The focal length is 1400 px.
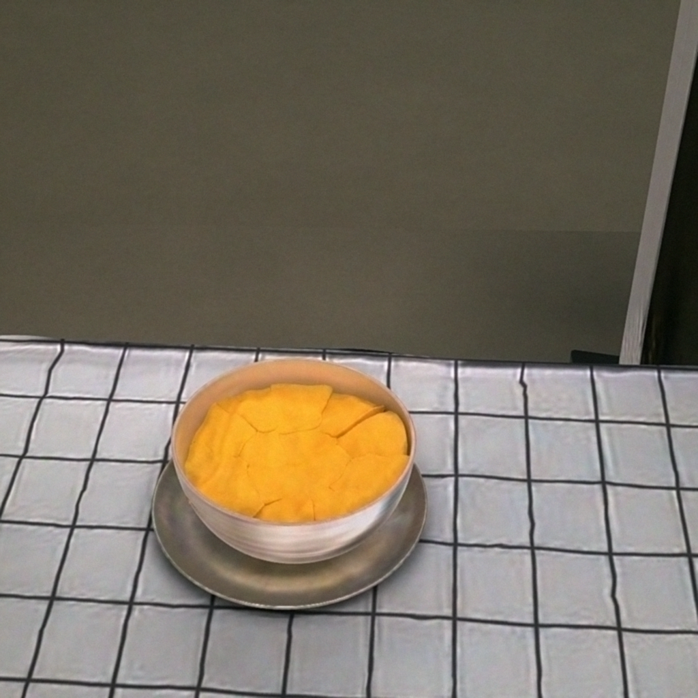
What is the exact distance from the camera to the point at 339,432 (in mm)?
684

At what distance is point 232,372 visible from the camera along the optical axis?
2.299ft

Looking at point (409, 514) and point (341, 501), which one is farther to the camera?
point (409, 514)

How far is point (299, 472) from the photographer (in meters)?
0.673

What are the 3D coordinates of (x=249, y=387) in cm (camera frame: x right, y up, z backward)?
(-5.0, -1.9, -71.1)

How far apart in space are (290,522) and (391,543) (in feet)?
0.265

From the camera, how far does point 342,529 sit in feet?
2.070

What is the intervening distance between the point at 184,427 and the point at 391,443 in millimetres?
100

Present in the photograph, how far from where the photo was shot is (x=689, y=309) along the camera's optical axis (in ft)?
3.595

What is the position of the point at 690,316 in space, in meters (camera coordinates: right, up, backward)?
(0.267, 0.025, -1.101)

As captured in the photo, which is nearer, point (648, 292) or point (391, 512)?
point (391, 512)

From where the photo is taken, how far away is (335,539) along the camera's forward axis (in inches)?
25.00

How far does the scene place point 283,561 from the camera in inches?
25.56

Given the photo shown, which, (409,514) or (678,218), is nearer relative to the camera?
(409,514)

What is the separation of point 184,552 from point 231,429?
64 millimetres

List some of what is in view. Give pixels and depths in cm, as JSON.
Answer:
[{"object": "bowl", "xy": [341, 529], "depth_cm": 63.0}]

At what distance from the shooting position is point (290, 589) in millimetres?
664
